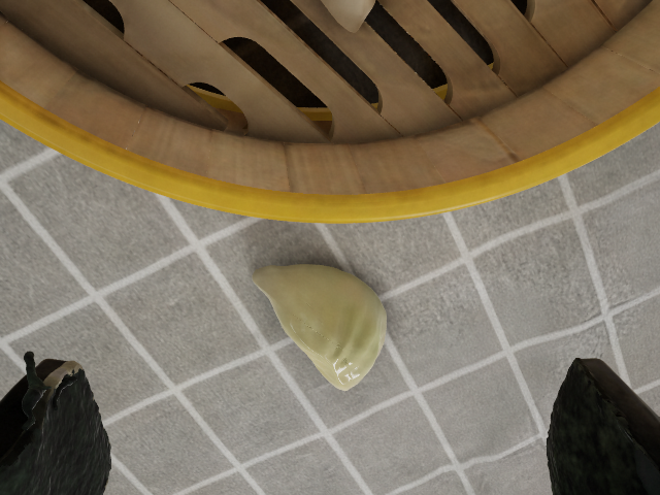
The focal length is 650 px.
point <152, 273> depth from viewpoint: 8.4 inches
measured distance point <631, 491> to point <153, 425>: 7.9 inches
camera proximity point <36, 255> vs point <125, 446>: Point <36, 255>
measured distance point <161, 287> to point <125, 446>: 2.9 inches
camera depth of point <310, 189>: 5.7 inches
